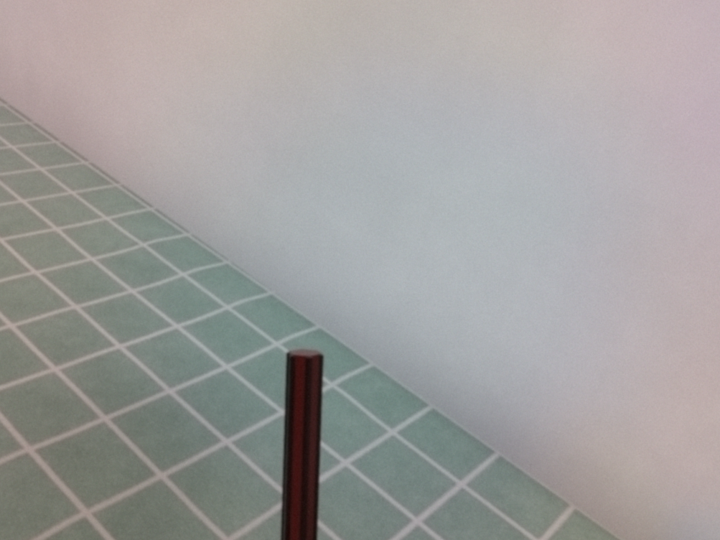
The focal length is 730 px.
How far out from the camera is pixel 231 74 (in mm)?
477

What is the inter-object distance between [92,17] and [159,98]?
0.10m

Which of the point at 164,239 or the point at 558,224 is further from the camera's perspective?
the point at 164,239

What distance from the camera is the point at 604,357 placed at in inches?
13.84

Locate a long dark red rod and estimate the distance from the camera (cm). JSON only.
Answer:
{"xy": [300, 409], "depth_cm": 14.8}

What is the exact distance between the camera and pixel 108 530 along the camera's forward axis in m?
0.30

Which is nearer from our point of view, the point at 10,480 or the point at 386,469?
the point at 10,480

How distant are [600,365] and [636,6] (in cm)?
16.5

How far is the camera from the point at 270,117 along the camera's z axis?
0.46 meters

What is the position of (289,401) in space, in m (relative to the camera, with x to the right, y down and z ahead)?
(-0.014, 0.027, 0.148)

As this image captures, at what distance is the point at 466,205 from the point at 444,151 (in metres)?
0.03

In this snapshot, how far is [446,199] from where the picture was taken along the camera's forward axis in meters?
0.39

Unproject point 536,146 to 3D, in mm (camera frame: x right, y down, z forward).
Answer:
(85, -59, 349)

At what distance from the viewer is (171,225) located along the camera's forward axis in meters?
0.55

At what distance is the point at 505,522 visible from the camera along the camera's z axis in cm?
36.1

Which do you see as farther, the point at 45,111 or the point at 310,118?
the point at 45,111

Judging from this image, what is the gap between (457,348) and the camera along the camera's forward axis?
1.340 feet

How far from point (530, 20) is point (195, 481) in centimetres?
26.5
